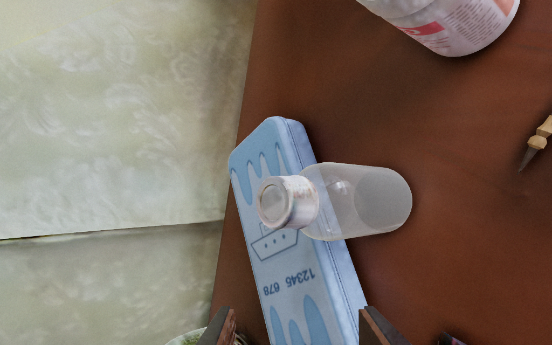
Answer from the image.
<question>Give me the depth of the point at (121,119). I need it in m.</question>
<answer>0.328 metres from the camera.</answer>
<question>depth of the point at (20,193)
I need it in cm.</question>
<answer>Depth: 28.6 centimetres.</answer>
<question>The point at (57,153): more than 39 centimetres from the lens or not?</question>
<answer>Nope</answer>
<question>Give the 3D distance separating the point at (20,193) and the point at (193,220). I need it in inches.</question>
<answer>The distance is about 6.7 inches.</answer>
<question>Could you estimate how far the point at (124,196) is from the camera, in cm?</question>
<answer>Close to 34.2 centimetres.</answer>
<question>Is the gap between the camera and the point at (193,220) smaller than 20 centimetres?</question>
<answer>Nope</answer>
